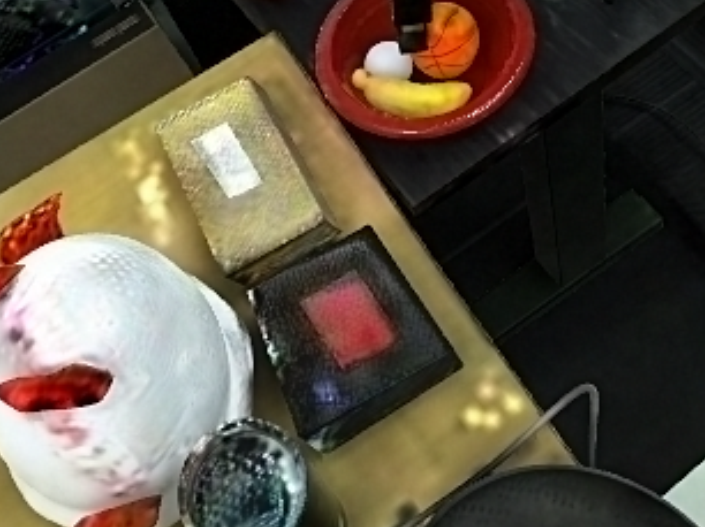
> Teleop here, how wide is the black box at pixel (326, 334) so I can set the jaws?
Roughly 11.1 centimetres.
